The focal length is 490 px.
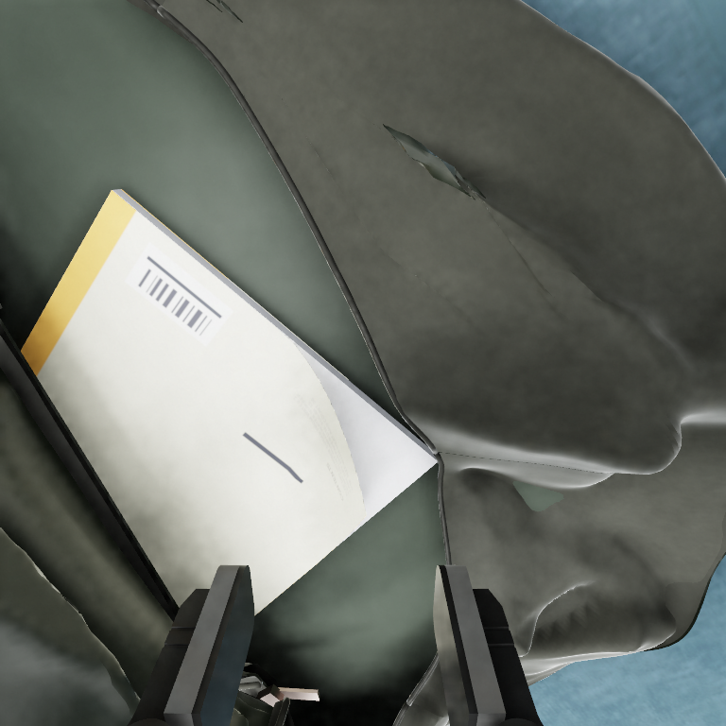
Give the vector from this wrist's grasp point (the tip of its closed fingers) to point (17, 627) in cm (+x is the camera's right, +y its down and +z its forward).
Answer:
(-8.1, 0.6, 0.0)

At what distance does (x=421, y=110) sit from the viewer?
10.7 cm

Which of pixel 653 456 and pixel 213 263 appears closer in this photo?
pixel 653 456

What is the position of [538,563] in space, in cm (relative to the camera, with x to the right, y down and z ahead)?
(6.8, 7.8, 18.9)

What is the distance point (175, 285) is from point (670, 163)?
0.482 feet

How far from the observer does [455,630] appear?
0.103m

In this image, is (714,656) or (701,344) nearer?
(701,344)

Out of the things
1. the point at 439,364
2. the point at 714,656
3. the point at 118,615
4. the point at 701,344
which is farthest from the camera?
the point at 714,656

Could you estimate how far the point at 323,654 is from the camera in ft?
0.786

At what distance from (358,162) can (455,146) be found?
0.024 meters

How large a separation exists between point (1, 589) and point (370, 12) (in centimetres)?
16.6

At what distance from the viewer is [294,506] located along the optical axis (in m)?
0.199

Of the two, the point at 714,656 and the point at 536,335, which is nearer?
the point at 536,335

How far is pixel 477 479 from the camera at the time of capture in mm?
186

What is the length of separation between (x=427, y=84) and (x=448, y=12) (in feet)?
0.064

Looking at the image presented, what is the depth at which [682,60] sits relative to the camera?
0.135 m

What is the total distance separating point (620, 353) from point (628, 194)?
0.121 ft

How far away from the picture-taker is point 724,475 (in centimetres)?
14.5

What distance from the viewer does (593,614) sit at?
19.2cm

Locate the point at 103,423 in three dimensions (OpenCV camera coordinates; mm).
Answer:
(-104, 25, 196)

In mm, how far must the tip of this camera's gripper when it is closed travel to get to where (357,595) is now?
109

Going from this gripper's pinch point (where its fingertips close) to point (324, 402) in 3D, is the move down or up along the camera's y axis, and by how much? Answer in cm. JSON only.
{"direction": "up", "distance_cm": 4.6}

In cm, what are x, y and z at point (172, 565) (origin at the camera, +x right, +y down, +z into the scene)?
(-8.7, 9.2, 22.2)

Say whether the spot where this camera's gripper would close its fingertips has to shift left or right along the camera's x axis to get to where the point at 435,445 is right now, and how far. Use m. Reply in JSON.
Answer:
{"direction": "right", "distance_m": 0.029}

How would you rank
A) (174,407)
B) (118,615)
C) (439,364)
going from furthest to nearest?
(174,407) → (118,615) → (439,364)

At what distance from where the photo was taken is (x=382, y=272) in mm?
122

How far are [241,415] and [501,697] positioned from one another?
0.415 feet
